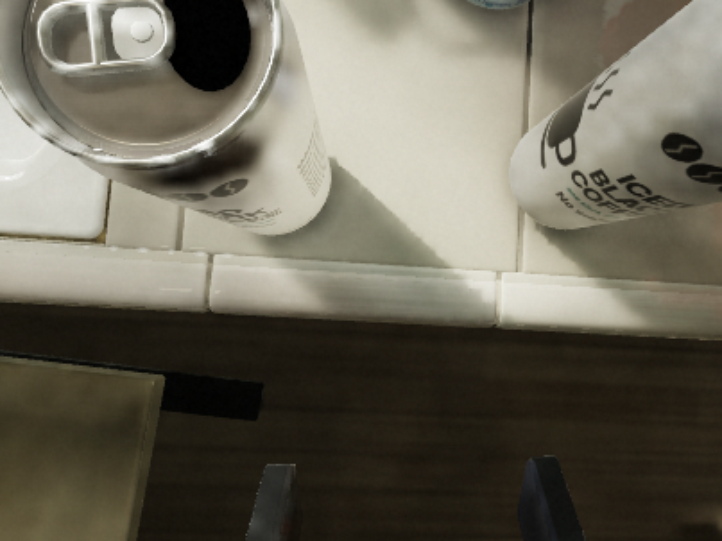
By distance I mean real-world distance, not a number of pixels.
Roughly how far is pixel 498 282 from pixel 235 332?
0.989 m

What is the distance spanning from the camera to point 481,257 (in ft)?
0.817

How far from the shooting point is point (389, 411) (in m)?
1.165

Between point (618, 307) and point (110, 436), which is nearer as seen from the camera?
point (618, 307)

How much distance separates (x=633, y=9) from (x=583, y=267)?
0.147m

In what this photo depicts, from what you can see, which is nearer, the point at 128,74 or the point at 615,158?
the point at 128,74

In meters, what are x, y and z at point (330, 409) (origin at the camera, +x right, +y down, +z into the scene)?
(-0.066, 0.319, 1.164)

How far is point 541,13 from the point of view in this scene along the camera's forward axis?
24.9cm

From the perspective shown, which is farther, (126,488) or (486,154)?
(126,488)

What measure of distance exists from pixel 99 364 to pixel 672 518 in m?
1.367

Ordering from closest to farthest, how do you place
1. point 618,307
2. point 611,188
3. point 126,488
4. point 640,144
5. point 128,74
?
point 128,74 → point 640,144 → point 611,188 → point 618,307 → point 126,488

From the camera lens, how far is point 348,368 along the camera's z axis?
1.164 metres

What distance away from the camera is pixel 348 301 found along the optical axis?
24.7 centimetres

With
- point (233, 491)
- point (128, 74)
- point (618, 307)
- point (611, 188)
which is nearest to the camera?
point (128, 74)

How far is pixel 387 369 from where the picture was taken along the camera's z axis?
116.5cm

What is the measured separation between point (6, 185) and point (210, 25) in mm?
207

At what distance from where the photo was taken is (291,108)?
4.21 inches

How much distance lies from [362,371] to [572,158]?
3.390 ft

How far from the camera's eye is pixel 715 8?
3.99 inches

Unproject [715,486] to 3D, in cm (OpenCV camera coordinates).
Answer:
(87.5, 52.8, 117.1)

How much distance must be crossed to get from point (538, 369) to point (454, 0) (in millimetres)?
1067

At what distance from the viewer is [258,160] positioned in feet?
0.360

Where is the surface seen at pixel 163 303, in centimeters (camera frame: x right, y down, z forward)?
(-9.6, 1.5, 24.8)
